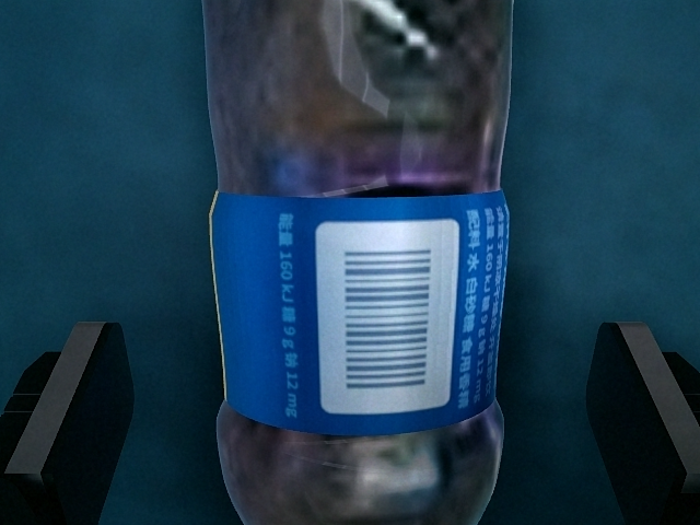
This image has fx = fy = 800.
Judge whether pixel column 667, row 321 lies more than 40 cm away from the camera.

No.

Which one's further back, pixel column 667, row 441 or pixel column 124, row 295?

Pixel column 124, row 295.

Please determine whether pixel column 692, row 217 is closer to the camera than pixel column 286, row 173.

No.

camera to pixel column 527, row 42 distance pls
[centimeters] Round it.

18 cm.

